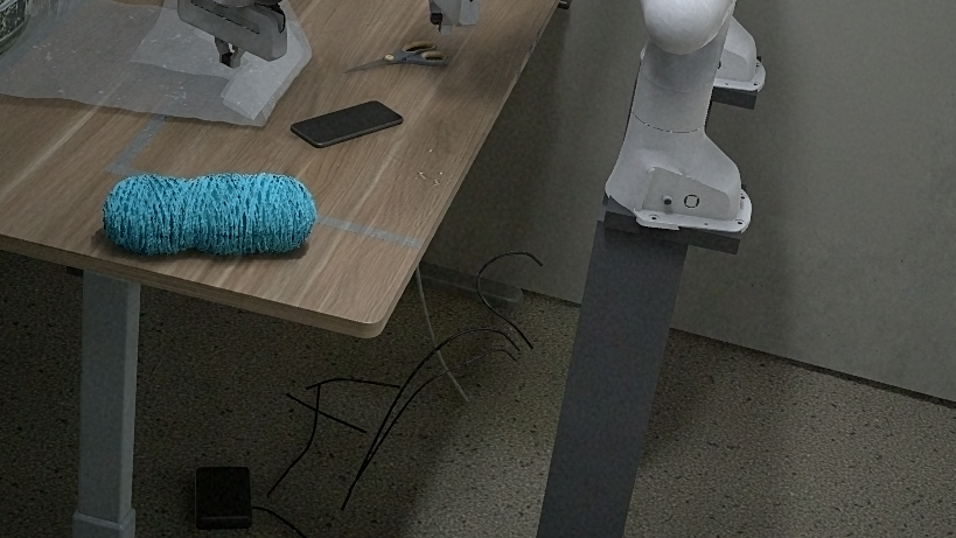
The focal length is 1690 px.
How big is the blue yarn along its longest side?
At its longest, the blue yarn measures roughly 0.27 meters.

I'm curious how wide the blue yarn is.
The estimated width of the blue yarn is 0.11 meters.

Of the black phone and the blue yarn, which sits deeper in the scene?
Checking the black phone against the blue yarn, the farther from the camera turns out to be the black phone.

